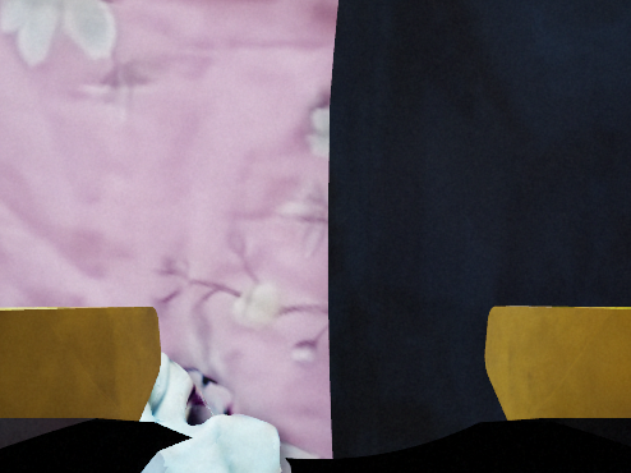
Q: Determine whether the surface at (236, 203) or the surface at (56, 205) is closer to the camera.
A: The surface at (236, 203)
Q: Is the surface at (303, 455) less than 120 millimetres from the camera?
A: No
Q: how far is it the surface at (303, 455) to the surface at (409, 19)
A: 215 millimetres
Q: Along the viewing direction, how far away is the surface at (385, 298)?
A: 153 millimetres
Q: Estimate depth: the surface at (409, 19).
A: 137 millimetres
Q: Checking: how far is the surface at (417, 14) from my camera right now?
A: 136 millimetres
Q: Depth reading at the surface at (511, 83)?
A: 140 millimetres
